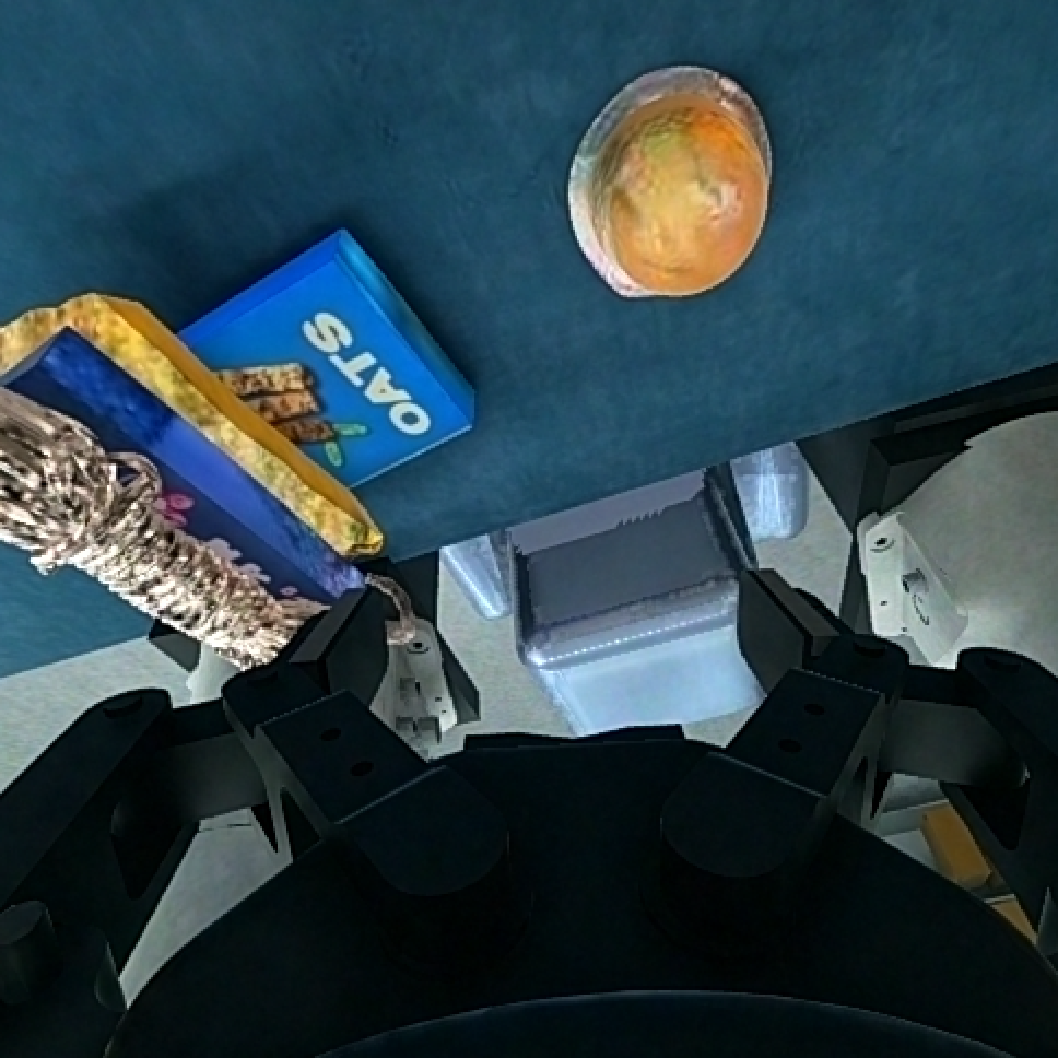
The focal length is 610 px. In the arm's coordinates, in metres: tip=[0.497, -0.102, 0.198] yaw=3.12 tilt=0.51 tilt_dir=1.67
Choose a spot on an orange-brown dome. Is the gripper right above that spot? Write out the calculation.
Orange-brown dome: pixel (702, 173)
Spot straight below the gripper: (516, 273)
Gap right in the picture ~ 0.071 m
Gap up in the picture ~ 0.053 m
Picture right, in the arm's axes = (cos(yaw), sin(yaw)) = (cos(3.12), sin(3.12)) = (-1.000, 0.022)
Picture up, in the arm's axes = (-sin(yaw), cos(yaw)) = (-0.022, -1.000)
Move = gap right * picture right + gap up * picture up = 0.071 * (-1.000, 0.022) + 0.053 * (-0.022, -1.000) = (-0.072, -0.051) m
Target = tip + move = (0.497, -0.102) + (-0.072, -0.051) = (0.425, -0.153) m
Length of the move = sqrt((-0.072)**2 + (-0.051)**2) = 0.088 m
Lined up (within 0.02 m)? 0.088 >= 0.02, so no
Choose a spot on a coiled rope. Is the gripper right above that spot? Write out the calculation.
Coiled rope: pixel (88, 514)
Spot straight below the gripper: (516, 273)
Gap right in the picture ~ -0.151 m
Gap up in the picture ~ -0.015 m
Picture right, in the arm's axes = (cos(yaw), sin(yaw)) = (cos(3.12), sin(3.12)) = (-1.000, 0.022)
Picture up, in the arm's axes = (-sin(yaw), cos(yaw)) = (-0.022, -1.000)
Move = gap right * picture right + gap up * picture up = -0.151 * (-1.000, 0.022) + (-0.015) * (-0.022, -1.000) = (0.151, 0.012) m
Target = tip + move = (0.497, -0.102) + (0.151, 0.012) = (0.648, -0.090) m
Length of the move = sqrt(0.151**2 + 0.012**2) = 0.151 m
Lined up (within 0.02 m)? 0.151 >= 0.02, so no
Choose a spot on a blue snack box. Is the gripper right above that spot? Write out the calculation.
Blue snack box: pixel (339, 322)
Spot straight below the gripper: (516, 273)
Gap right in the picture ~ -0.078 m
Gap up in the picture ~ -0.001 m
Picture right, in the arm's axes = (cos(yaw), sin(yaw)) = (cos(3.12), sin(3.12)) = (-1.000, 0.022)
Picture up, in the arm's axes = (-sin(yaw), cos(yaw)) = (-0.022, -1.000)
Move = gap right * picture right + gap up * picture up = -0.078 * (-1.000, 0.022) + (-0.001) * (-0.022, -1.000) = (0.078, -0.001) m
Target = tip + move = (0.497, -0.102) + (0.078, -0.001) = (0.575, -0.103) m
Length of the move = sqrt(0.078**2 + (-0.001)**2) = 0.078 m
Lined up (within 0.02 m)? 0.078 >= 0.02, so no
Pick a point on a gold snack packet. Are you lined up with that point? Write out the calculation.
Gold snack packet: pixel (195, 401)
Spot straight below the gripper: (516, 273)
Gap right in the picture ~ -0.139 m
Gap up in the picture ~ -0.018 m
Picture right, in the arm's axes = (cos(yaw), sin(yaw)) = (cos(3.12), sin(3.12)) = (-1.000, 0.022)
Picture up, in the arm's axes = (-sin(yaw), cos(yaw)) = (-0.022, -1.000)
Move = gap right * picture right + gap up * picture up = -0.139 * (-1.000, 0.022) + (-0.018) * (-0.022, -1.000) = (0.139, 0.015) m
Target = tip + move = (0.497, -0.102) + (0.139, 0.015) = (0.636, -0.087) m
Length of the move = sqrt(0.139**2 + 0.015**2) = 0.140 m
Lined up (within 0.02 m)? 0.140 >= 0.02, so no
